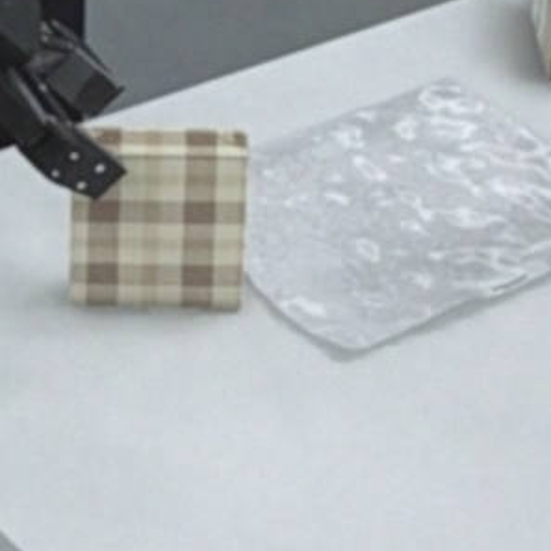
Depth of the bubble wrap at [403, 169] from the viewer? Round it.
about 140 cm
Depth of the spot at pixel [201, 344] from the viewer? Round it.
about 123 cm
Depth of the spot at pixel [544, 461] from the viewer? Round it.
about 116 cm
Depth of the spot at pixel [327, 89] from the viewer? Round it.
about 149 cm
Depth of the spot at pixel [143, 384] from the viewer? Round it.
about 119 cm
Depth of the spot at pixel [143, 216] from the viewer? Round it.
about 122 cm
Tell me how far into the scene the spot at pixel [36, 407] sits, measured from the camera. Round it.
about 117 cm
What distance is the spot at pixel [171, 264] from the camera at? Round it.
about 124 cm
